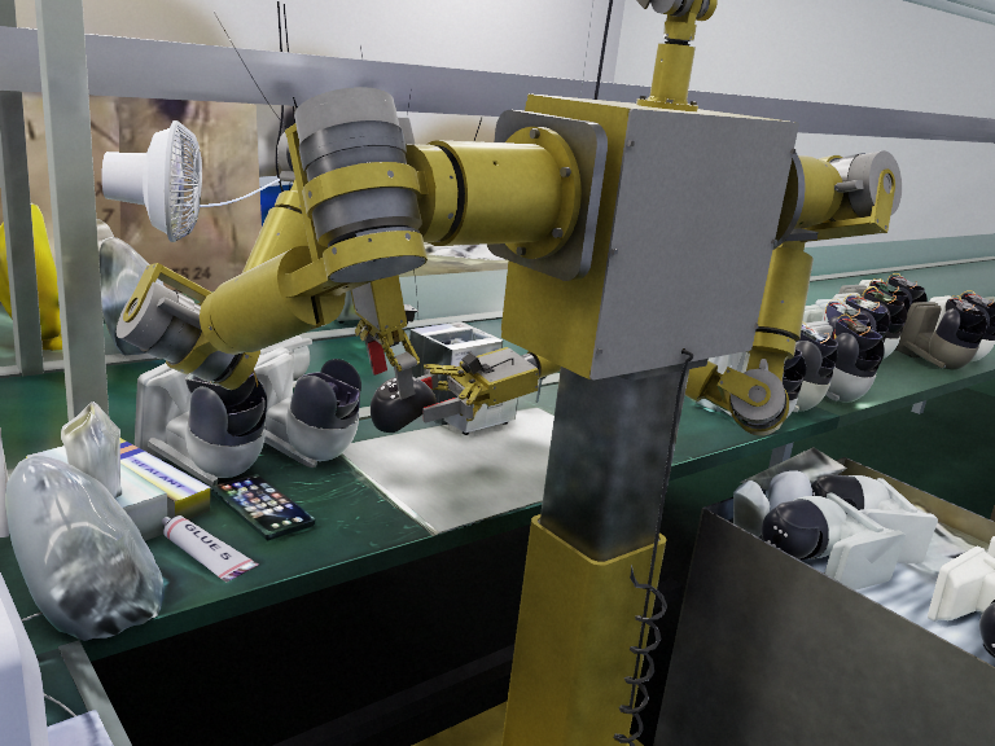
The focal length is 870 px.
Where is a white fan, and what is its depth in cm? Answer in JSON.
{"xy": [158, 194], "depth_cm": 110.1}
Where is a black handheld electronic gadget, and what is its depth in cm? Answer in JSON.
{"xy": [267, 504], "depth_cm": 124.5}
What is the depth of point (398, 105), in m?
1.938
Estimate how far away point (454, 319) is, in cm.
226.9
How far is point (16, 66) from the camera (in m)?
1.464
